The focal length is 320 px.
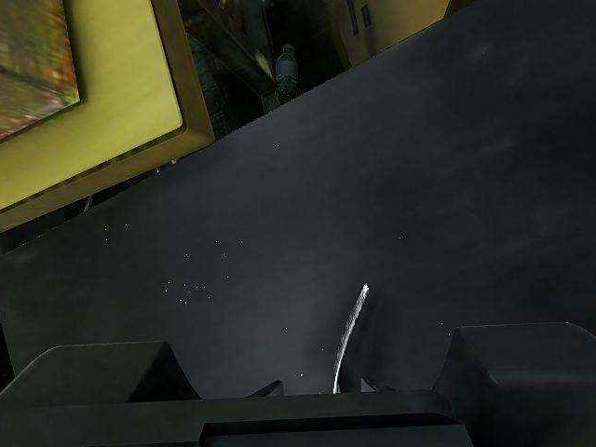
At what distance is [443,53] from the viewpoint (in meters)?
0.146

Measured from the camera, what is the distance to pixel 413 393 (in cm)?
3.7

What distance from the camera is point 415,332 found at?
5.89 inches

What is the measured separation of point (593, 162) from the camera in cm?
12.6

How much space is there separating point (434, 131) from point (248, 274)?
0.119m

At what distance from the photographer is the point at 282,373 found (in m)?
0.172

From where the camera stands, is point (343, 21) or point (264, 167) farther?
point (343, 21)

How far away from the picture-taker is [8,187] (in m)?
0.206

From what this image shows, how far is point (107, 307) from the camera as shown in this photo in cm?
21.3

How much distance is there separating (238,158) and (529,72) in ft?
0.471

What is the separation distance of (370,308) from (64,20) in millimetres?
222

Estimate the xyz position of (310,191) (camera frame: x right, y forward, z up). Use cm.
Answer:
(0.7, 16.7, 1.7)

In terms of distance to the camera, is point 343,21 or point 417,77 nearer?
point 417,77

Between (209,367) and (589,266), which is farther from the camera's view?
(209,367)

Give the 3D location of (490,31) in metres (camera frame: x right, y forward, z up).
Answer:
(0.086, 0.139, 0.086)

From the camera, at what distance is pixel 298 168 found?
0.556 ft

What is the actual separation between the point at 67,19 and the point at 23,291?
0.180 metres
